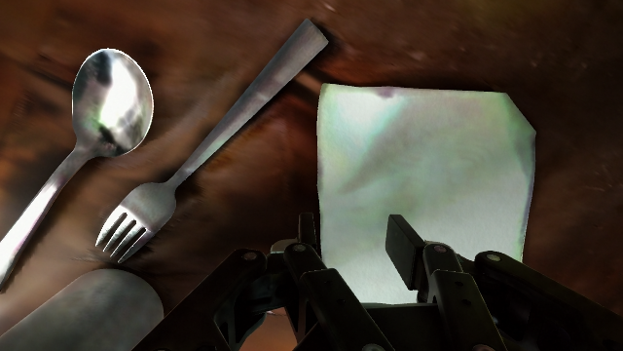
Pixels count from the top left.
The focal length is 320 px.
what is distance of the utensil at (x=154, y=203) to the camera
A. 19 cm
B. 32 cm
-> A.
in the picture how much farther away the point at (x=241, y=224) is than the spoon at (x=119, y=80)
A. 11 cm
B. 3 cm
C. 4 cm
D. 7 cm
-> C.
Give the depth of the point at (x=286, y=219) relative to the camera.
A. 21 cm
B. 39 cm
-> A.
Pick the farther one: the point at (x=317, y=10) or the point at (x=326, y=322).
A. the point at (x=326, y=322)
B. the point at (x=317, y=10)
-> B.
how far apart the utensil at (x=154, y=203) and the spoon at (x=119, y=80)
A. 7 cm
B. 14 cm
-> A.
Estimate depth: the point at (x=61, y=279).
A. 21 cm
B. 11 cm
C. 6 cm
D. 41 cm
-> A.
